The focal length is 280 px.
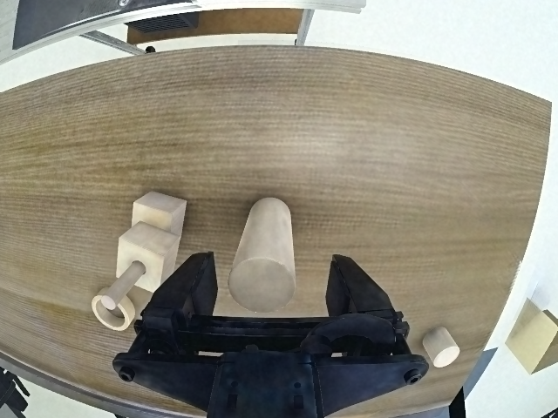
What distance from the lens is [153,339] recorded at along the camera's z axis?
8.4 cm

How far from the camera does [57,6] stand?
138 millimetres

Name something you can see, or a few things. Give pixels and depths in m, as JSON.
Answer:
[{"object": "light wooden cube", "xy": [173, 215], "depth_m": 0.173}, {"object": "tall light wooden cylinder", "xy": [271, 290], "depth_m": 0.118}, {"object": "short light wooden cylinder", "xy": [434, 340], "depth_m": 0.227}, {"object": "light wooden ring", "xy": [115, 322], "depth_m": 0.229}, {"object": "thin wooden rod", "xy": [134, 271], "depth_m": 0.142}]

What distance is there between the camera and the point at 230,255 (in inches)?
8.40

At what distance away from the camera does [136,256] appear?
14.9cm

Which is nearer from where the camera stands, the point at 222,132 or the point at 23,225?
the point at 222,132

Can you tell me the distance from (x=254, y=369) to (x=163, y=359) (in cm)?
2.8

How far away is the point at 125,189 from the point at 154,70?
9.2cm

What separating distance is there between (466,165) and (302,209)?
136 millimetres

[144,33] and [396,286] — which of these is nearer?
[396,286]

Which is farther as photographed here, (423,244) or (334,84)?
(423,244)

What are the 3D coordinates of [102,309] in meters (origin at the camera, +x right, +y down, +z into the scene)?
(-0.172, 0.098, 0.228)

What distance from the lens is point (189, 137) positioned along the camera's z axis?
0.610 ft

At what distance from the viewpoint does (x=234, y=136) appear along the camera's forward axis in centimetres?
18.6

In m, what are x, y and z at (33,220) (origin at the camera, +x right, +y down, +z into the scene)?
(-0.243, 0.012, 0.207)

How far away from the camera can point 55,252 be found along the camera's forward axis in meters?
0.218

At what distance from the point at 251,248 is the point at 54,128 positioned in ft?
0.675

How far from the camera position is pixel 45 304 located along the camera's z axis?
0.240 m
